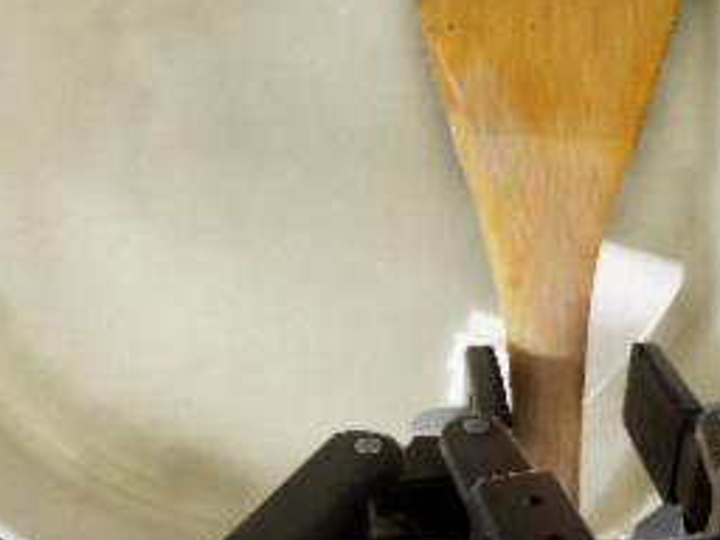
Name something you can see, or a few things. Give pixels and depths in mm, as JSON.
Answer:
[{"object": "wooden utensil", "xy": [547, 88], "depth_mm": 178}]

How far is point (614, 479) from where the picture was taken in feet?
0.552

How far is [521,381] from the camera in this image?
15.7cm

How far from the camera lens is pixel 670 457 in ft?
0.421

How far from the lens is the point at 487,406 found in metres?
0.131

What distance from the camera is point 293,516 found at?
9.7cm

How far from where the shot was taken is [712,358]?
0.169 meters

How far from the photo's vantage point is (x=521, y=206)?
0.555 feet
